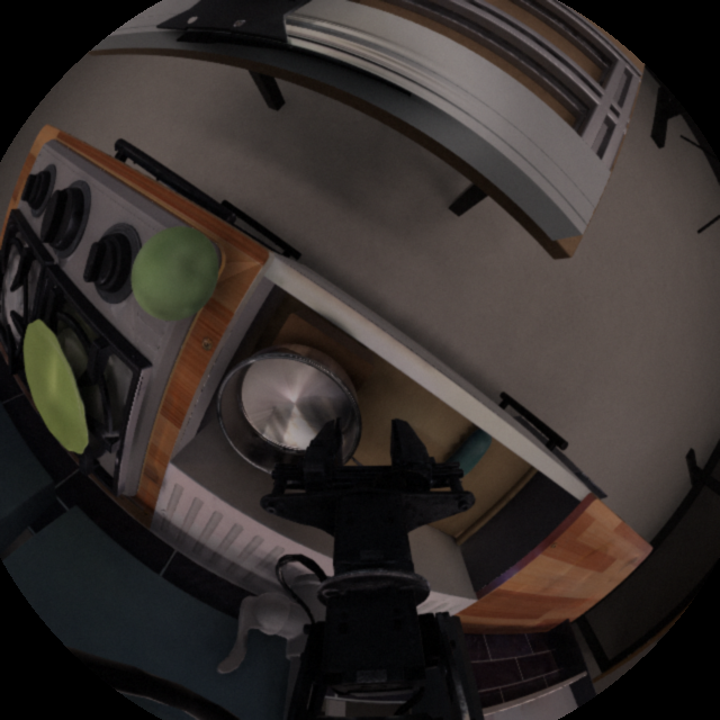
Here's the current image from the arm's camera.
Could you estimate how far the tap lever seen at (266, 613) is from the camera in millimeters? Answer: Around 134 millimetres.
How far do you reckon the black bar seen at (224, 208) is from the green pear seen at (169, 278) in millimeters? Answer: That's roughly 132 millimetres.
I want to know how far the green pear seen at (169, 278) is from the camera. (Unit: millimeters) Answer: 85 millimetres, roughly.
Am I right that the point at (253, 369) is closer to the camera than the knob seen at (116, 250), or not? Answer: no
